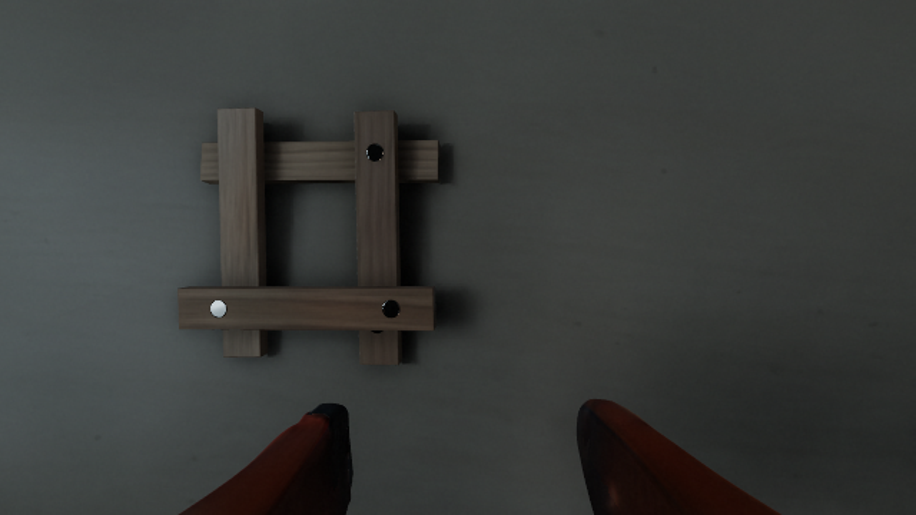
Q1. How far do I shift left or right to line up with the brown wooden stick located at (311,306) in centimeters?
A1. I'd say 6 centimetres to the left.

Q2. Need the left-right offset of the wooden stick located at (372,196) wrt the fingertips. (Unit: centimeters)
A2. Looks like 4 centimetres to the left.

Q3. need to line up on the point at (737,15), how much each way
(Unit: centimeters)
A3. 12 centimetres to the right and 12 centimetres up.

